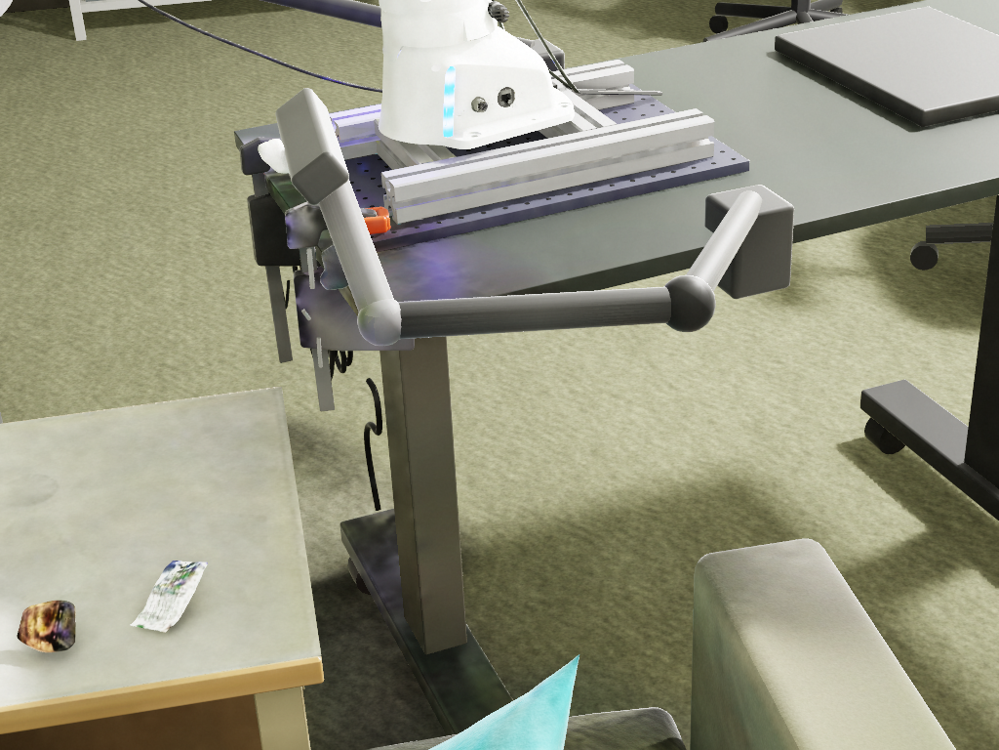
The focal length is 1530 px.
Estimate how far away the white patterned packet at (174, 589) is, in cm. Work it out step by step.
Physical size: about 8.0 cm
Edge pixels: (151, 628), (190, 562)
Size in the image = sqrt((190 - 151)^2 + (628 - 562)^2) = 77 px
Depth = focal length * physical size / size in the image = 1530 * 8.0 / 77 = 159.0 cm
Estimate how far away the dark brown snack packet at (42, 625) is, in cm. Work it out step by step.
Physical size: about 5.7 cm
Edge pixels: (19, 625), (75, 625)
Size in the image = 75 - 19 = 56 px
Depth = focal length * physical size / size in the image = 1530 * 5.7 / 56 = 155.7 cm
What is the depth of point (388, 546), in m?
2.236
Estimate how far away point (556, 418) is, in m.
2.729
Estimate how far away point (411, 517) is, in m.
1.920
